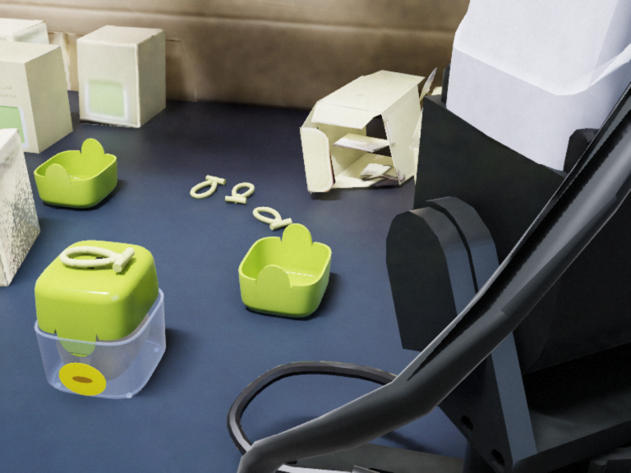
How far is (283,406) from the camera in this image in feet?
1.030

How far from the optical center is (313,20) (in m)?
0.606

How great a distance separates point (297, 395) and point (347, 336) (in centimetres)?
4.9

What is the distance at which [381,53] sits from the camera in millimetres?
608

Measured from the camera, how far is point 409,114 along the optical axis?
0.529m

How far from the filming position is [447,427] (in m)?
0.305

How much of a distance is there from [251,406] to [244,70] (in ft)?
1.282

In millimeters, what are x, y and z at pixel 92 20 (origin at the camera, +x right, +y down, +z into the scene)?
(-193, -188, 649)

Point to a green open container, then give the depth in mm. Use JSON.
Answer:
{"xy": [287, 268], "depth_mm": 405}

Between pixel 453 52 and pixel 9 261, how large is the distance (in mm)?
288

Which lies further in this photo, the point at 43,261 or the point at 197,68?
the point at 197,68

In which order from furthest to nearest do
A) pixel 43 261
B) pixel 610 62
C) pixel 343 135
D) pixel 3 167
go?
pixel 343 135 → pixel 43 261 → pixel 3 167 → pixel 610 62

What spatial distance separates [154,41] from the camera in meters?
0.599

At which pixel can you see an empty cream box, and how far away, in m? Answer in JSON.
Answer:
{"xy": [346, 131], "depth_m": 0.536}

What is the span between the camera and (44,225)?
0.452m

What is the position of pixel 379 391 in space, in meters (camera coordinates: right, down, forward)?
(0.012, 0.029, 0.138)

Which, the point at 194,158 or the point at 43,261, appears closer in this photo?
the point at 43,261

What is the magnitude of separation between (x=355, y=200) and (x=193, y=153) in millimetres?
139

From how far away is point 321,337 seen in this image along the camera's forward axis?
0.357m
